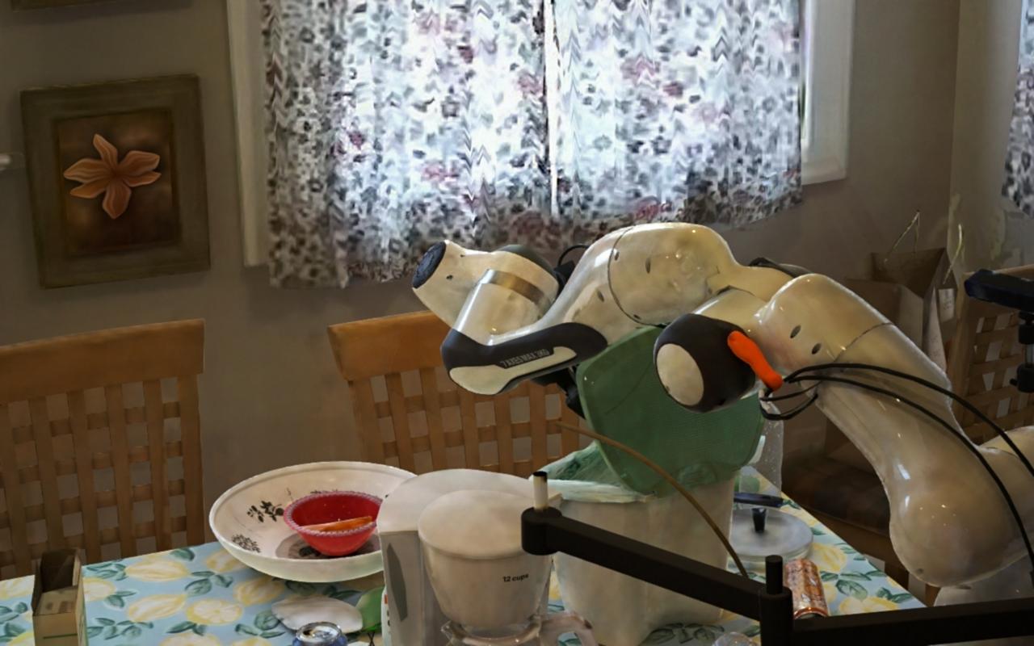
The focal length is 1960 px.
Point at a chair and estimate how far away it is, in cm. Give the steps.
Pixel: (107, 362)
Edges: (101, 330), (102, 544)
Apparent size = sqrt((102 - 101)**2 + (544 - 330)**2) = 214 px
True size ~ 34.9 cm
Depth = focal length * true size / apparent size = 1960 * 34.9 / 214 = 319.6 cm
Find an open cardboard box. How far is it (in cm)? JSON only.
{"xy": [62, 572], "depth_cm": 243.3}
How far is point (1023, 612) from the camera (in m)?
1.391
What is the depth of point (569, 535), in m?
1.463
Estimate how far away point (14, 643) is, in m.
2.557
